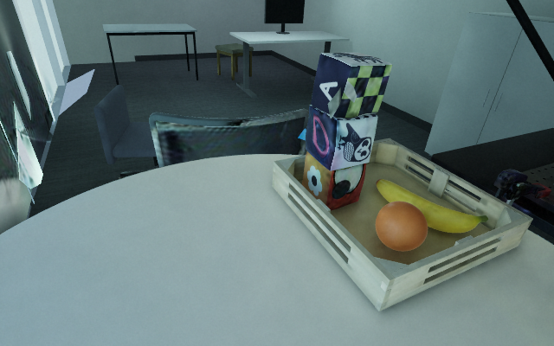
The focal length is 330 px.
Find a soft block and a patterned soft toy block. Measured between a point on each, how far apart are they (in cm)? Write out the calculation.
Soft block: at (357, 85), depth ≈ 45.2 cm
Patterned soft toy block: at (344, 147), depth ≈ 49.6 cm
Offset across the image ≈ 8.3 cm
Depth offset = 49.6 − 45.2 = 4.4 cm
Distance = √(offset across the image² + depth offset²) = √(8.3² + 4.4²) = 9.4 cm
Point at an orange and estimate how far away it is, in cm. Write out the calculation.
Position in the image: (411, 227)
Edges: (401, 201), (401, 251)
Apparent size = 251 − 201 = 50 px
Physical size ≈ 6.9 cm
Distance = focal length × physical size ÷ apparent size = 330 × 6.9 ÷ 50 = 45.5 cm
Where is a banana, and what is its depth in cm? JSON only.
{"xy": [444, 218], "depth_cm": 50.2}
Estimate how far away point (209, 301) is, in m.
0.40
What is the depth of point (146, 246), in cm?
47.0
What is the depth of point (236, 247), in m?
0.48
